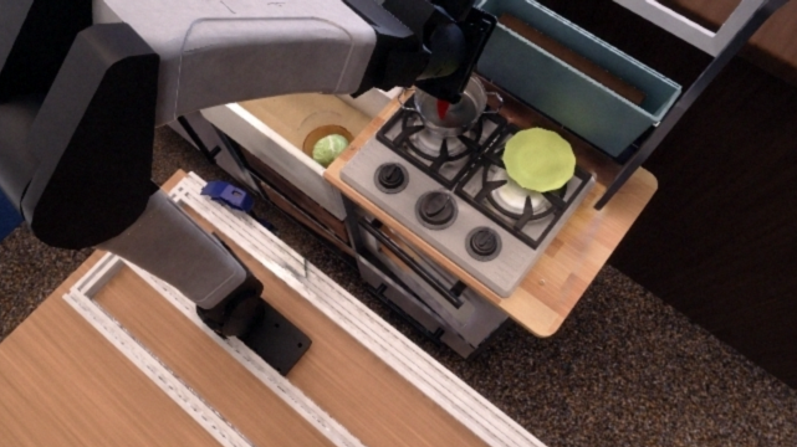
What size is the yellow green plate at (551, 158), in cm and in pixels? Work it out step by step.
Real size ≈ 9.4 cm
Edge pixels: (505, 151), (574, 168)
Apparent size = √((574 − 505)² + (168 − 151)²) = 71 px
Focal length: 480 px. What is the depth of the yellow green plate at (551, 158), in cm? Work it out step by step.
Depth = focal length × real size / apparent size = 480 × 9.4 / 71 = 63.5 cm
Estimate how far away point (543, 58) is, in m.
0.562
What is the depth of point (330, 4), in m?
0.356
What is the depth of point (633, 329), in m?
1.150
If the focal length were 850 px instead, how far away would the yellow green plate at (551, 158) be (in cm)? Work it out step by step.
Depth = focal length × real size / apparent size = 850 × 9.4 / 71 = 112.5 cm
